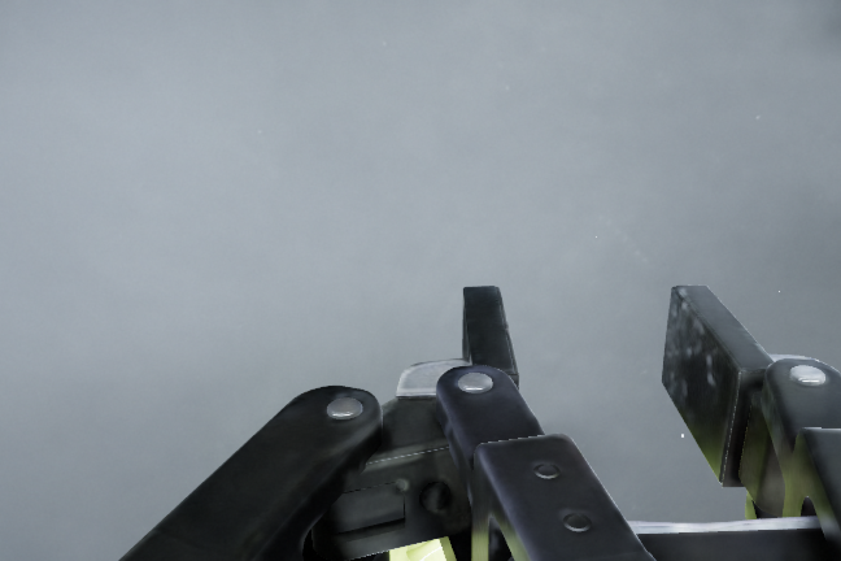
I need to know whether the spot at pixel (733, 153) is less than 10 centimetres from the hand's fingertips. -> No.
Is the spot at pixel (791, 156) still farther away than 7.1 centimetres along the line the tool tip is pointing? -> Yes.
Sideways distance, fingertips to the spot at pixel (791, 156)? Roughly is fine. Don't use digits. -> Eleven centimetres to the right.
